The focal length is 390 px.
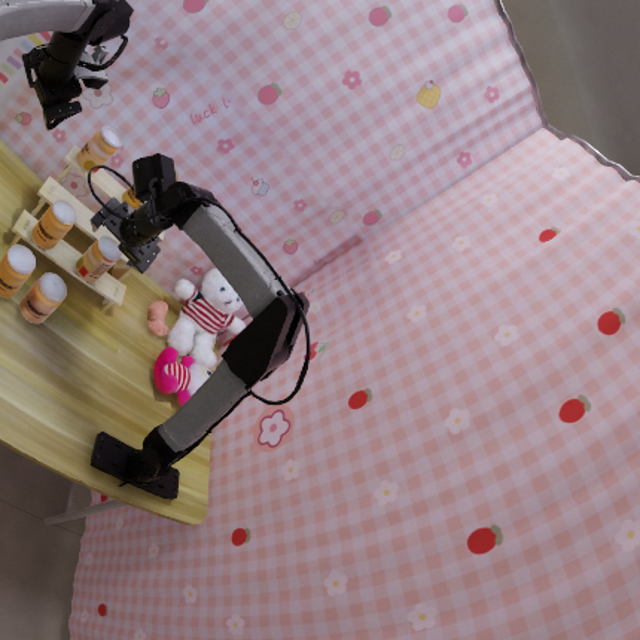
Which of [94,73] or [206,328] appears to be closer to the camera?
[94,73]

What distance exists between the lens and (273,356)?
0.501m

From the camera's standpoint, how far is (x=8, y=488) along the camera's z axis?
901 millimetres

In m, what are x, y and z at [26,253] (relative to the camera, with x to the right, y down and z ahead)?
(-0.525, -0.101, 0.544)

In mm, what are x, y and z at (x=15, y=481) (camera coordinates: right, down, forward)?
(-987, 591, 940)

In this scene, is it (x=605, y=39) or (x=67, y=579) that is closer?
(x=67, y=579)

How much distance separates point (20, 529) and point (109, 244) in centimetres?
102.2

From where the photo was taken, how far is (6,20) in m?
0.185

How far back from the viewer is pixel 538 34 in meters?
1.248

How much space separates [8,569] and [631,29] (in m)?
2.839

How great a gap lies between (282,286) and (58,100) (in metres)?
0.446

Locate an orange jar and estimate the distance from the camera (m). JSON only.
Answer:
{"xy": [109, 252], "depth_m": 0.695}

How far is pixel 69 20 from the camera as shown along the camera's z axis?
0.876ft

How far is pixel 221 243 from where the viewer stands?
1.708 feet

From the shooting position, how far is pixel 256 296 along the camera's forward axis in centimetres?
50.8

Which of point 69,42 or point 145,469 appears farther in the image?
point 145,469

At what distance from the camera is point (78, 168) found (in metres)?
0.654

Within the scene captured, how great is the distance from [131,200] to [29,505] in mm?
1082
